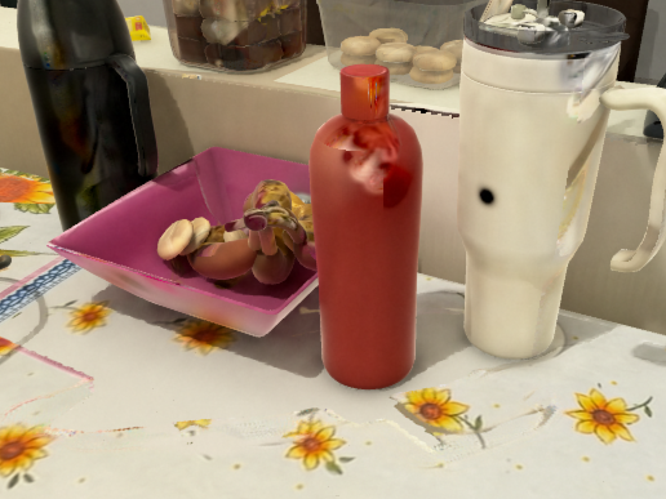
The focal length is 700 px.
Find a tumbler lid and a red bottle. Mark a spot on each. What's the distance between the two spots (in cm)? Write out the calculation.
Tumbler lid: pixel (587, 23), depth ≈ 49.6 cm
Red bottle: pixel (377, 160), depth ≈ 44.6 cm
Difference in the image plane ≈ 18.2 cm
Depth difference = 49.6 - 44.6 = 5.0 cm
Distance = √(difference in the image plane² + depth difference²) = √(18.2² + 5.0²) = 18.9 cm
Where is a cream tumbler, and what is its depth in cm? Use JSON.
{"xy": [533, 172], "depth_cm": 47.1}
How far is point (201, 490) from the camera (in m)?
0.462
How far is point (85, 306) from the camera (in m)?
0.649
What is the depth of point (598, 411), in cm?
52.0
